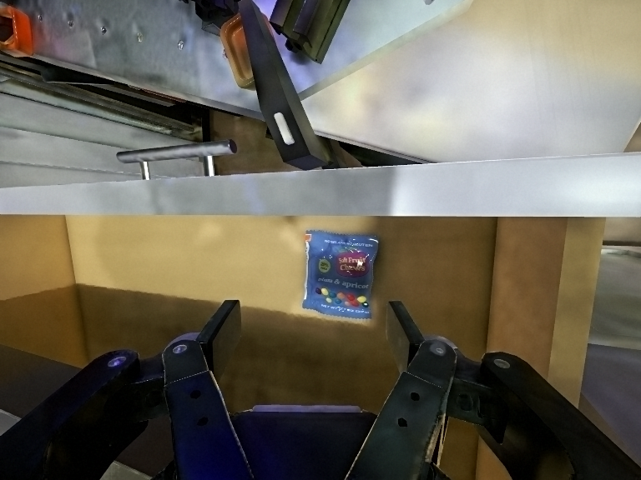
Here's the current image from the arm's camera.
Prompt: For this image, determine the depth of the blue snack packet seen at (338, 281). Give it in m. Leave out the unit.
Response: 0.24

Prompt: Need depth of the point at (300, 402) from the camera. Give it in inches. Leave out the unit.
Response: 11

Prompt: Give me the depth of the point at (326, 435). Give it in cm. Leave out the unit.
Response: 6

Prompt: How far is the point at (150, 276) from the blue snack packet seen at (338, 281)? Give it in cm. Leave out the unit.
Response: 25

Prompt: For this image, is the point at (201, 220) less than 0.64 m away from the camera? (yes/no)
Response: Yes.

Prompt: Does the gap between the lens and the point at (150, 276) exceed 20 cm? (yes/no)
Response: Yes.

